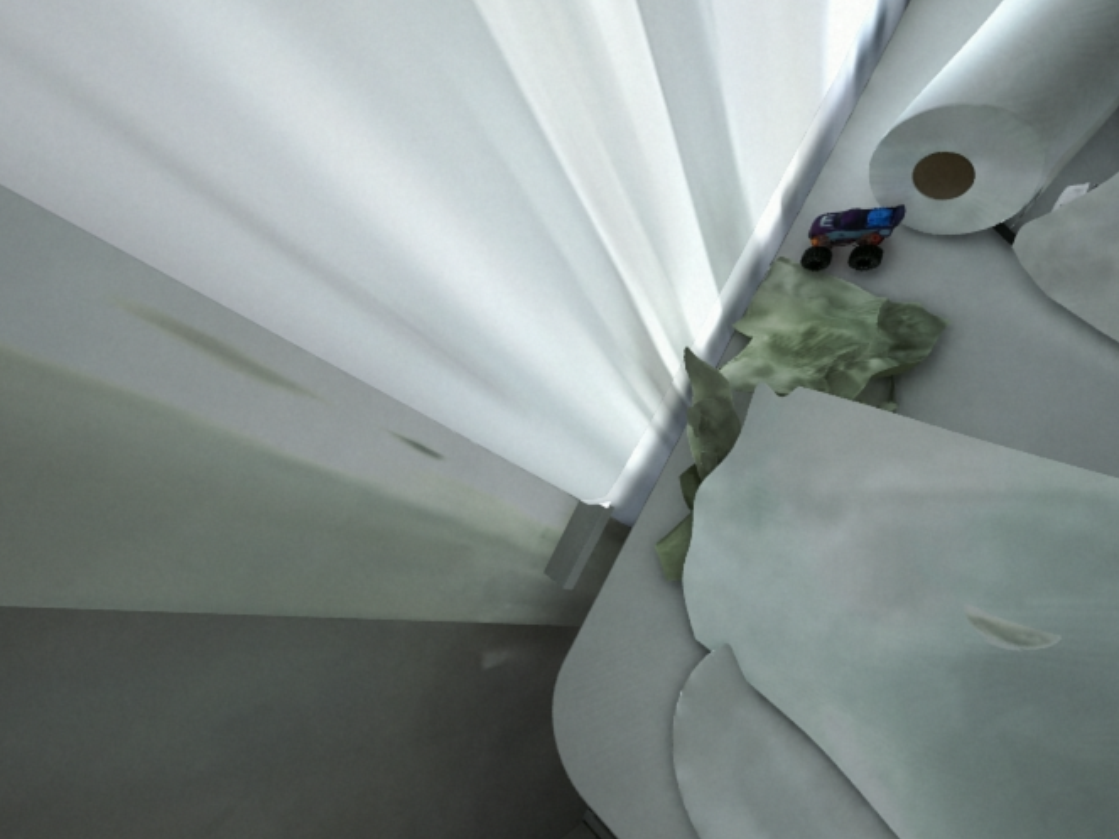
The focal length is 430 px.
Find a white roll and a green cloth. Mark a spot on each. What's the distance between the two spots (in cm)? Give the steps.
White roll: pixel (991, 144), depth ≈ 31.8 cm
Green cloth: pixel (792, 313), depth ≈ 43.2 cm
Difference across the image ≈ 12.5 cm
Depth difference = 43.2 - 31.8 = 11.4 cm
Distance = √(difference across the image² + depth difference²) = √(12.5² + 11.4²) = 16.9 cm
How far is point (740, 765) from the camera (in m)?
0.33
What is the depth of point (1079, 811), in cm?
18.2
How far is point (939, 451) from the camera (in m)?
0.17
